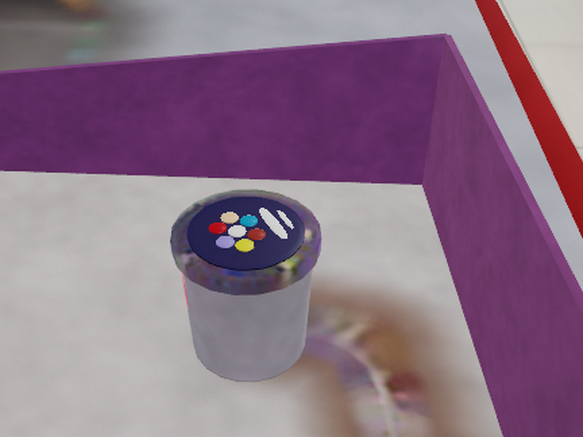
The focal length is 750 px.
the spot at x=514, y=417 depth value:
9 inches.
estimated depth of the spot at x=381, y=292:
11 inches.
range the spot at x=262, y=89 to the spot at x=362, y=430:
6 inches.
farthest of the spot at x=262, y=89 and the spot at x=362, y=430:
The spot at x=262, y=89.
the spot at x=304, y=364 range from camera:
10 inches.
